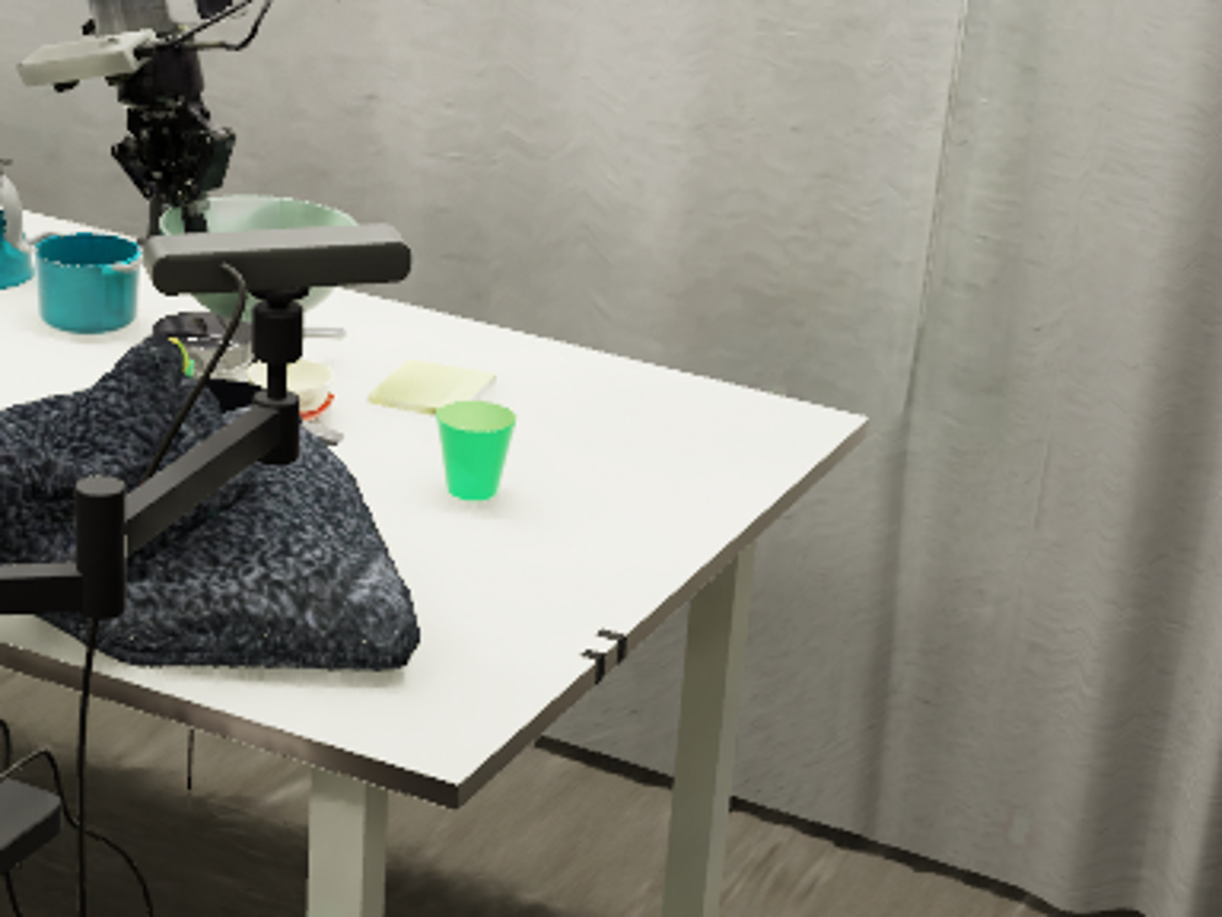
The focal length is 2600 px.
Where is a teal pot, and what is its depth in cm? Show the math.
Location: (97, 297)
Edge pixels: (35, 283), (140, 283)
Size in the image = 140 − 35 = 105 px
Actual size ≈ 11.0 cm
Distance = focal length × actual size / size in the image = 2600 × 11.0 / 105 = 272.4 cm
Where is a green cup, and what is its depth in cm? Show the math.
Location: (482, 440)
Edge pixels: (477, 401), (477, 502)
Size in the image = 502 − 401 = 101 px
Actual size ≈ 10.3 cm
Distance = focal length × actual size / size in the image = 2600 × 10.3 / 101 = 265.1 cm
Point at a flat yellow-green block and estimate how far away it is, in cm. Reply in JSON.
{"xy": [421, 386], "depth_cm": 273.1}
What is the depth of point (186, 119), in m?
2.203
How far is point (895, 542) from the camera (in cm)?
324.9
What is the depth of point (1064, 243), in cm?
301.7
